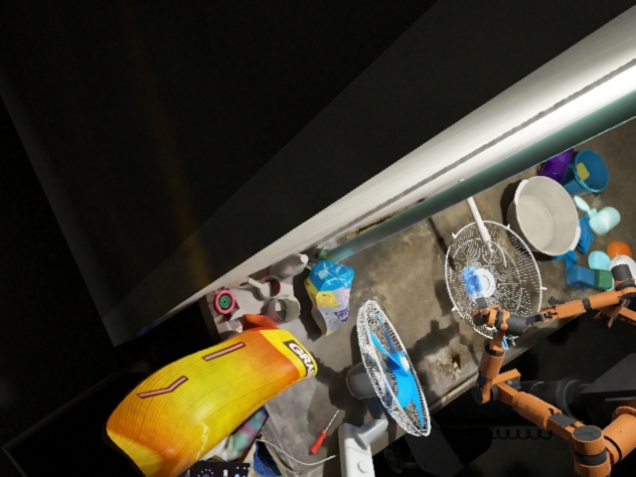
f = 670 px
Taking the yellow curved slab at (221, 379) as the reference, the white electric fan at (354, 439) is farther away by 1.0 feet.
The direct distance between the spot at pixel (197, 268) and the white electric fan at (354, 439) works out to 2.4 feet.
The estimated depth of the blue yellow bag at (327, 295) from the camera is 6.5 feet.
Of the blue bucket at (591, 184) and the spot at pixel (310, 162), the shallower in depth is the spot at pixel (310, 162).
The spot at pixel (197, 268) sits 5.3 feet from the camera.
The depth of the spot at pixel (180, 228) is 5.3 feet.
